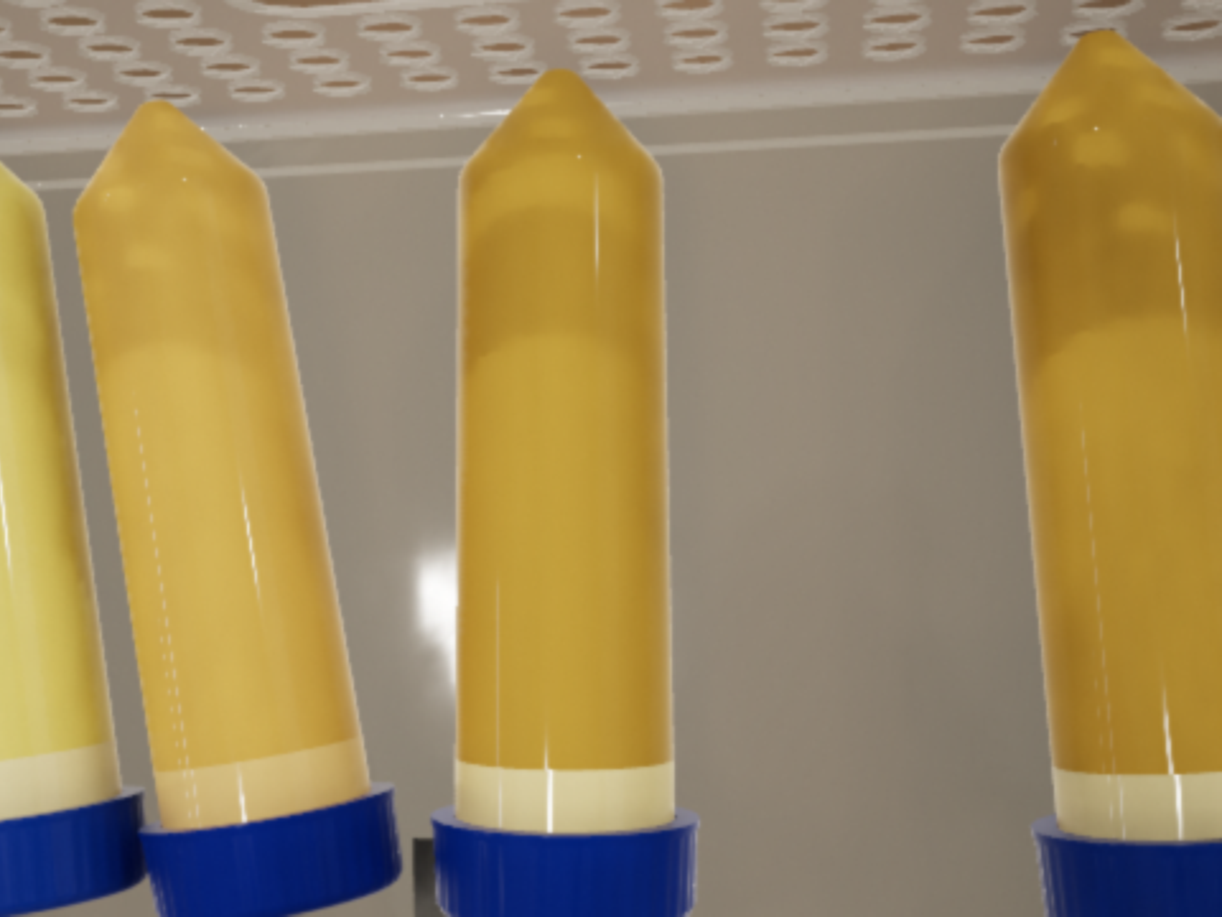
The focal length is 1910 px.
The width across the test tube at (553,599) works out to 27 mm.
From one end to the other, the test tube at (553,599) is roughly 97 mm.
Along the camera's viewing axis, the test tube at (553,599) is 235 mm out.
